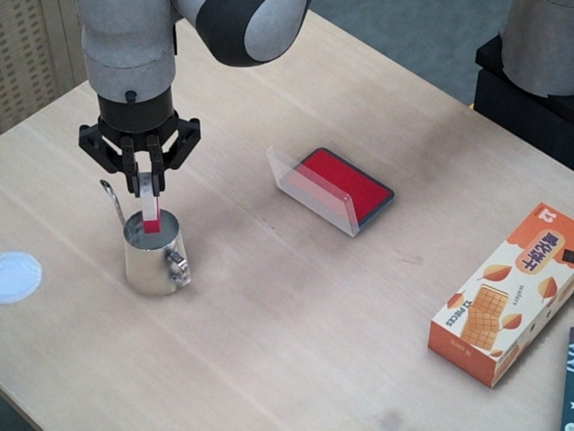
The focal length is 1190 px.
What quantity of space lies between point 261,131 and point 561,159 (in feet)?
1.381

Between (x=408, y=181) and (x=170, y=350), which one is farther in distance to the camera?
(x=408, y=181)

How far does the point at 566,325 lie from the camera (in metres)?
1.353

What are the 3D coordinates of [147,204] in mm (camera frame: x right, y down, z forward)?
(-153, -12, 1311)

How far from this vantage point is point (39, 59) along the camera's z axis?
6.656 ft

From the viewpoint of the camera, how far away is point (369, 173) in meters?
1.510

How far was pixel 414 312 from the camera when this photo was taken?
1.367 meters

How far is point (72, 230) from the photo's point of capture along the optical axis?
1.453m

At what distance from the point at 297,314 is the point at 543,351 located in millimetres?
279

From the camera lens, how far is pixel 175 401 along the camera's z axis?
1.293 m

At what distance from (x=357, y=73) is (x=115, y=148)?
0.347m

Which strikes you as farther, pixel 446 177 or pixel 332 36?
pixel 332 36

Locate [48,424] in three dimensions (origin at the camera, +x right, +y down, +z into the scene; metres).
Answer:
(-0.254, 0.223, 1.276)

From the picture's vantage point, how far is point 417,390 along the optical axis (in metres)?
1.299

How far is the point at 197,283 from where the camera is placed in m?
1.398

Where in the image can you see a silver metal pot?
(156,261)

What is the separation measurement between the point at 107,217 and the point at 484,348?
1.618 feet

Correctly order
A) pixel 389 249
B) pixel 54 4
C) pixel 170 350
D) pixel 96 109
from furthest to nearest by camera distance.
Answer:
pixel 54 4
pixel 96 109
pixel 389 249
pixel 170 350
